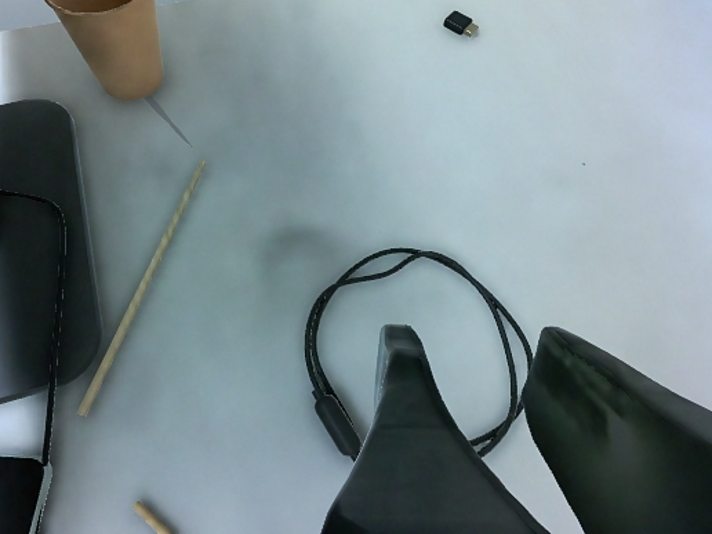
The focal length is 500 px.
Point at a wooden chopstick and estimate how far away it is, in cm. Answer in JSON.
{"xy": [115, 345], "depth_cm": 30.3}
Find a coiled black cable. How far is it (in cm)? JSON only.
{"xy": [341, 422], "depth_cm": 27.4}
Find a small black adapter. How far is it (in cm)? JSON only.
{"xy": [460, 22], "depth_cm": 42.5}
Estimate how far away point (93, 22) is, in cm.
32.2
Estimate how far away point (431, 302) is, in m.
0.321
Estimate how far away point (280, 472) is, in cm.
27.6
